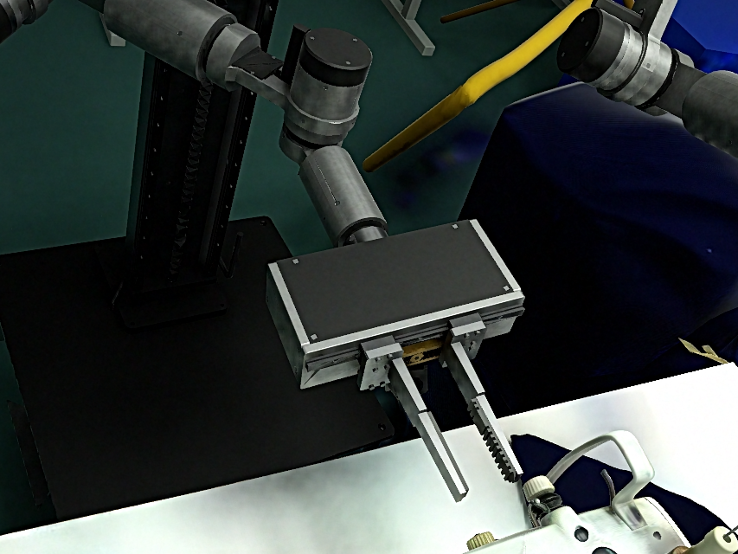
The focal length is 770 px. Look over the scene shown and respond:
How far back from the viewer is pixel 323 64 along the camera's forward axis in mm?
557

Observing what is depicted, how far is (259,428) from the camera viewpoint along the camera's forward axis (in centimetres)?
113.5

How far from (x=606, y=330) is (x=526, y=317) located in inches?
4.23

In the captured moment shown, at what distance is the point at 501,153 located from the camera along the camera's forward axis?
1.01 meters

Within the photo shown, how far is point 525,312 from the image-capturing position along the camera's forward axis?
3.283 ft

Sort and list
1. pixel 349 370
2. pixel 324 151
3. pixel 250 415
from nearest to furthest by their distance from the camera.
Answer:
pixel 349 370, pixel 324 151, pixel 250 415

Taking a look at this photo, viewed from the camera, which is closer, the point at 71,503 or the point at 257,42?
the point at 257,42

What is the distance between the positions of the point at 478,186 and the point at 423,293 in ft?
1.93

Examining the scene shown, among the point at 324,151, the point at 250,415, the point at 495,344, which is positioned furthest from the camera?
the point at 250,415

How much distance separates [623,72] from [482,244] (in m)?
0.27

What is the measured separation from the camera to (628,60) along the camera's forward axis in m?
0.70

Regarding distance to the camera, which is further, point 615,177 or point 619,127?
point 619,127

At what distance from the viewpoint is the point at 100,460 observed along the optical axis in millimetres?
1028

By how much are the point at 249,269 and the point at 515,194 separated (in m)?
0.55

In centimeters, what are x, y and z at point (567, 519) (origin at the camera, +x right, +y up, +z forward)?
(10.0, -12.2, 39.1)

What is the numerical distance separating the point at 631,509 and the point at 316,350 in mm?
200

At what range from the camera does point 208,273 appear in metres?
1.23

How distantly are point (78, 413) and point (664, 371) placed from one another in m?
0.79

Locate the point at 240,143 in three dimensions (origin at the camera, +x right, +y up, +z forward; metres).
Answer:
(-0.175, 0.182, 1.047)

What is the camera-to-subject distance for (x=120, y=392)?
1.11m

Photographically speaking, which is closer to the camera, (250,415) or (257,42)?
(257,42)

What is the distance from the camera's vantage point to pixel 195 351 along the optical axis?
3.913ft

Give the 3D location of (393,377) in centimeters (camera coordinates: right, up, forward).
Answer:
(1.6, -6.5, 50.0)
